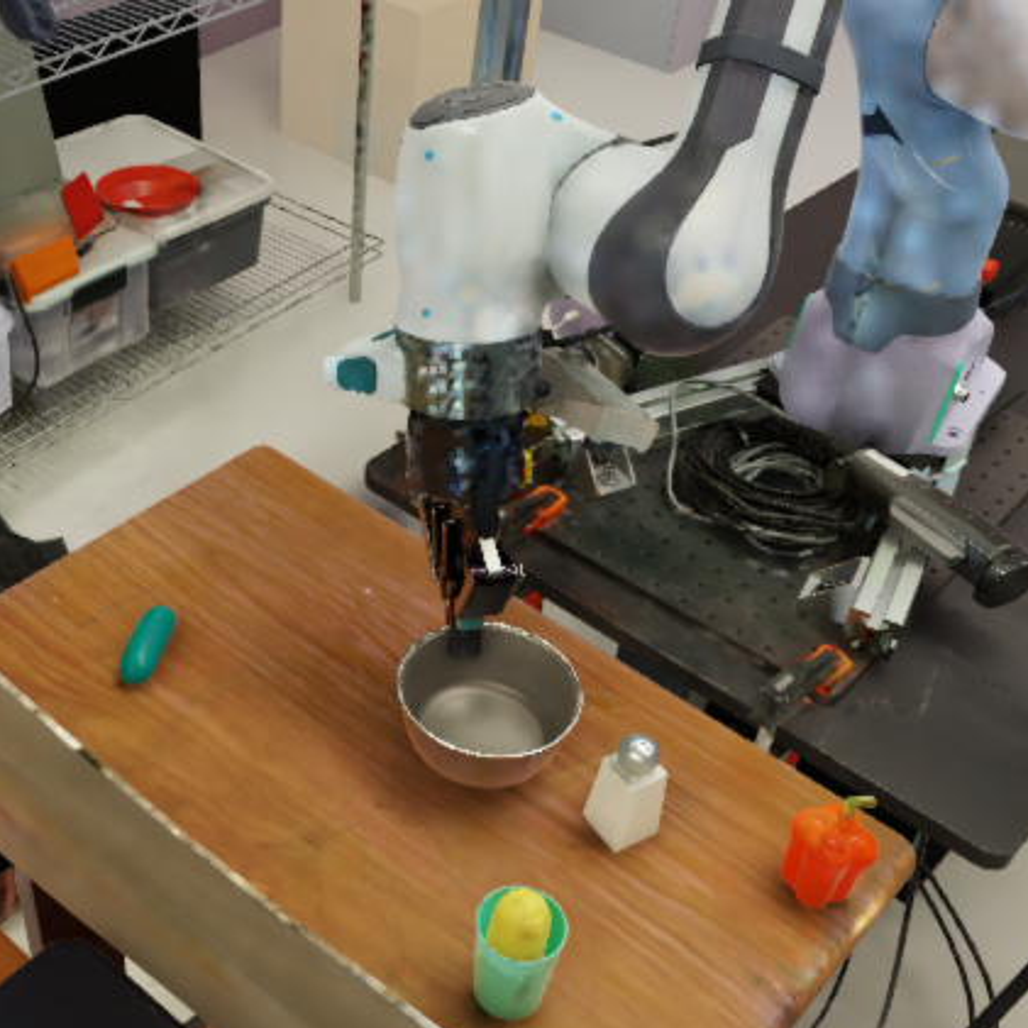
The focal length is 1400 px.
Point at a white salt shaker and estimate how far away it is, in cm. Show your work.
Pixel: (628, 807)
Edges: (596, 780), (661, 804)
Size in pixels = sqrt((661 - 596)^2 + (804 - 780)^2) = 69 px
Physical size ≈ 4.2 cm
Distance = focal length * physical size / size in pixels = 1400 * 4.2 / 69 = 85.2 cm
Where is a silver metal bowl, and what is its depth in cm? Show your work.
Pixel: (521, 680)
Edges: (423, 637), (547, 761)
Size in pixels = sqrt((547 - 423)^2 + (761 - 637)^2) = 175 px
Physical size ≈ 11.8 cm
Distance = focal length * physical size / size in pixels = 1400 * 11.8 / 175 = 94.4 cm
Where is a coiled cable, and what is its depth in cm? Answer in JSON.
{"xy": [797, 472], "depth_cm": 121.2}
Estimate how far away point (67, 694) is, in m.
0.95
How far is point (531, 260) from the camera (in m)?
0.79
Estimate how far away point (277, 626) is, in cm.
101.2
